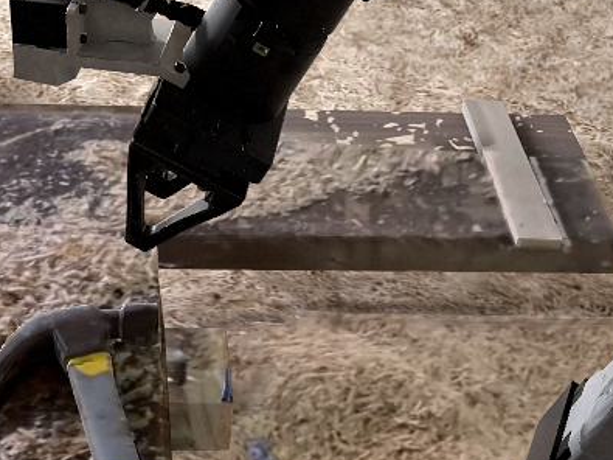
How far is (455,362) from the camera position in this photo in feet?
6.809

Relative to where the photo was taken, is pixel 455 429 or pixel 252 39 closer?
pixel 252 39

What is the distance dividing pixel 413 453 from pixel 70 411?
90.0 centimetres

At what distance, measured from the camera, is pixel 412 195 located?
1.412m

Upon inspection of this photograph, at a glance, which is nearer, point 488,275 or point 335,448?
point 335,448

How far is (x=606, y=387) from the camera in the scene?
71.1cm

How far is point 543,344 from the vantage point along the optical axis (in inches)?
87.96

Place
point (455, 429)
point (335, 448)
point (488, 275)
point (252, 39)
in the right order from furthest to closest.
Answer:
point (488, 275) → point (455, 429) → point (335, 448) → point (252, 39)

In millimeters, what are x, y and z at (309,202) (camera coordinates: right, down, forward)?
(3, -27, 1383)

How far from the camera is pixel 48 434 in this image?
935 mm

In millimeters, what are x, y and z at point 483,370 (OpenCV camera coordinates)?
(265, 211, 2089)

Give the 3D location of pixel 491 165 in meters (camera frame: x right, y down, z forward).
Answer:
(0.191, -0.067, 1.443)

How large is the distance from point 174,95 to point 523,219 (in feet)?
2.524

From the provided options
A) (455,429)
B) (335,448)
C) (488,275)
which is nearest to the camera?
(335,448)

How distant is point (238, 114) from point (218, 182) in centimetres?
3.5

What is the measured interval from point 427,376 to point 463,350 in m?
0.169

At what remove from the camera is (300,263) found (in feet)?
4.465

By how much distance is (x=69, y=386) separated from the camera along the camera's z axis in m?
0.973

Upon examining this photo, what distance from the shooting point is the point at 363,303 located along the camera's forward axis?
2.196 m

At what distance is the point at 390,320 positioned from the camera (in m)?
2.165

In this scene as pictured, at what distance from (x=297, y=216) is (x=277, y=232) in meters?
0.034

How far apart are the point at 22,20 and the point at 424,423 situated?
4.251 feet

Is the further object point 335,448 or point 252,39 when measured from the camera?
point 335,448
